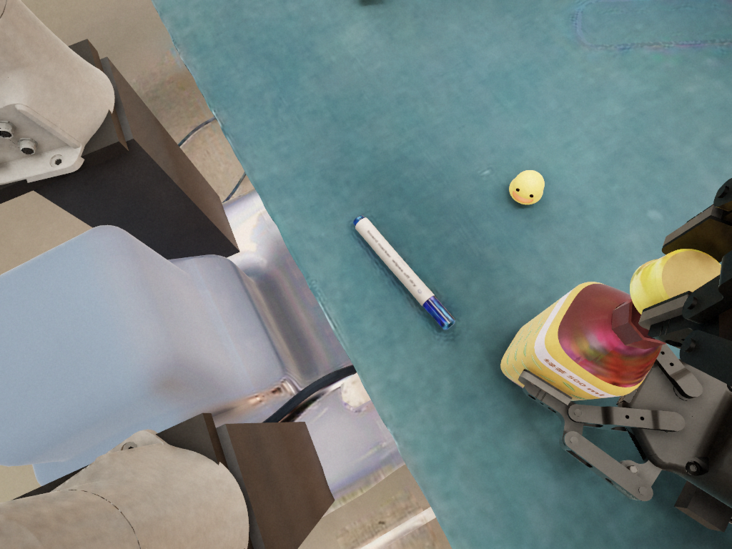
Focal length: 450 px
Let's figure out how wide the yellow duck is. [cm] Digits only.
3.5
depth of the white marker pen at column 377, row 239
[cm] Digits only.
46.1
depth of the yellow duck
[cm] Digits only.
45.6
